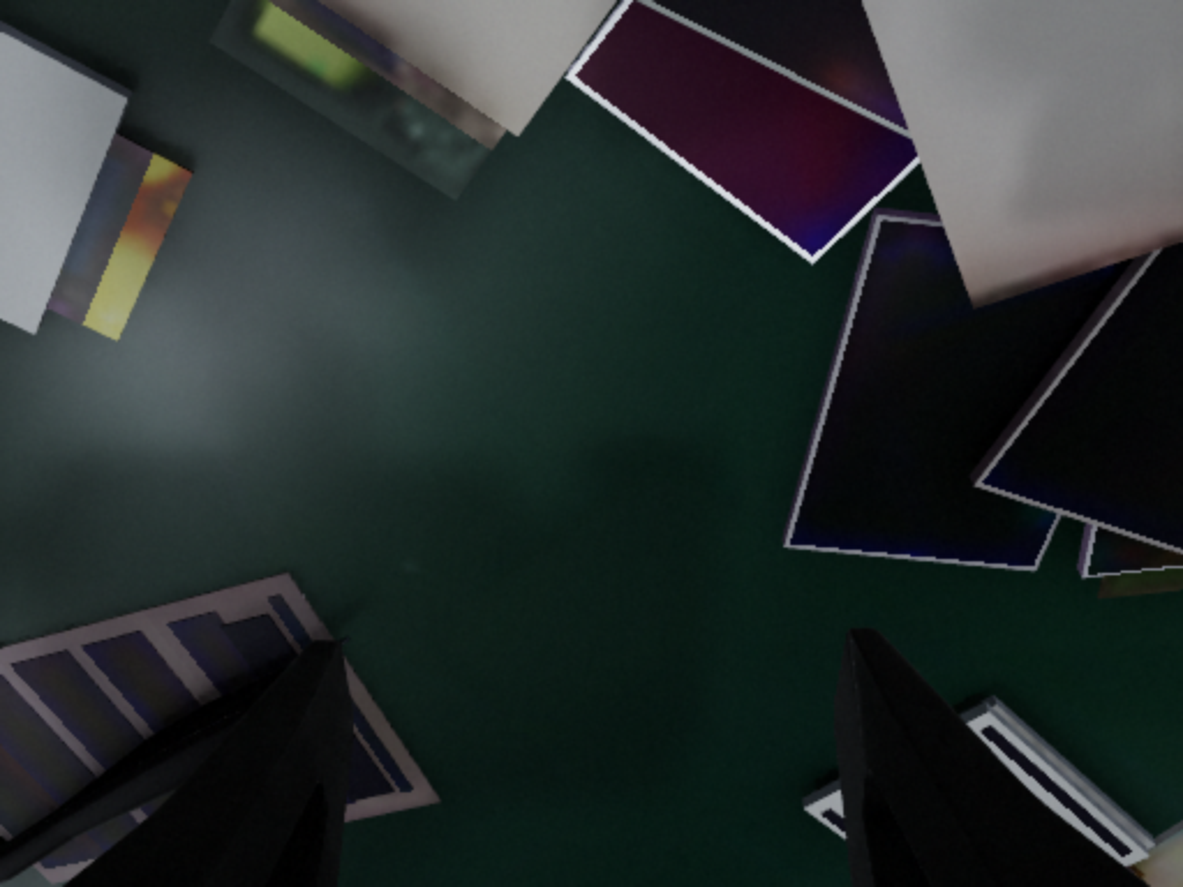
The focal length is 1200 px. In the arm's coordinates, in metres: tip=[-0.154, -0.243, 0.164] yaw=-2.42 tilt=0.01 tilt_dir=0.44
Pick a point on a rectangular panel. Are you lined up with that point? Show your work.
Rectangular panel: at (1112, 809)
Where the gripper would land: (597, 337)
Gap right in the picture ≈ 0.108 m
Gap up in the picture ≈ -0.114 m
Picture right, in the arm's axes = (cos(yaw), sin(yaw)) = (cos(-2.42), sin(-2.42)) = (-0.751, -0.661)
Picture up, in the arm's axes = (-sin(yaw), cos(yaw)) = (0.661, -0.751)
Move = gap right * picture right + gap up * picture up = 0.108 * (-0.751, -0.661) + (-0.114) * (0.661, -0.751) = (-0.156, 0.014) m
Target = tip + move = (-0.154, -0.243) + (-0.156, 0.014) = (-0.310, -0.229) m
Distance to move = sqrt((-0.156)^2 + 0.014^2) = 0.157 m
Lined up (within 0.02 m)? 0.157 >= 0.02, so no
